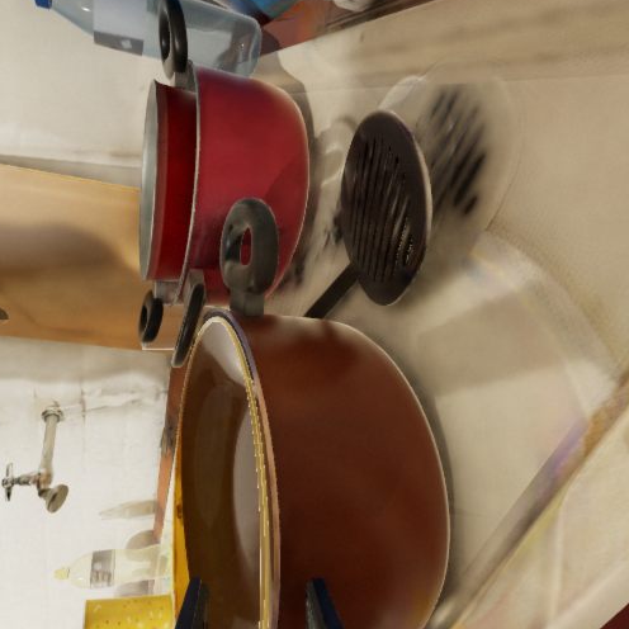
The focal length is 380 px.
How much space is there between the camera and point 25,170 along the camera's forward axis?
401mm

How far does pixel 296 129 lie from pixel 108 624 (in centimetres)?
93.6

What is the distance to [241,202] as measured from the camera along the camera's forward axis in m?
0.205

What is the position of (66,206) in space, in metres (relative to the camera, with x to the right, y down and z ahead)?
(-0.333, -0.148, 0.434)

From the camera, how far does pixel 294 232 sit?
1.033 ft

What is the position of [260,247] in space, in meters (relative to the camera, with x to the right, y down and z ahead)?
(-0.031, -0.035, 0.184)

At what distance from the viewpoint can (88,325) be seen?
0.516m

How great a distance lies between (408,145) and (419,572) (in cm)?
18.6

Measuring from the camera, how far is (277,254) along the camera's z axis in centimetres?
18.7

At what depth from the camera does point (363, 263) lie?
0.244 m

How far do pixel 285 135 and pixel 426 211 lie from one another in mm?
174

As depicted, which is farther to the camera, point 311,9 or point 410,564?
point 311,9

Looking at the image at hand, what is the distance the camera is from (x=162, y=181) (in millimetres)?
265

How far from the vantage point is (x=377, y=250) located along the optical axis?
22.1 centimetres

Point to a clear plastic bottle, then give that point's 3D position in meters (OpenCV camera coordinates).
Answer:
(100, 567), at (-0.425, 0.484, 0.672)

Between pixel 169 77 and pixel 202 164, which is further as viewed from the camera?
pixel 169 77

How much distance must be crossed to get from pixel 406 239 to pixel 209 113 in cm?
18.0

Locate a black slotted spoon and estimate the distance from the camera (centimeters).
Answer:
[369, 223], 22.6 centimeters
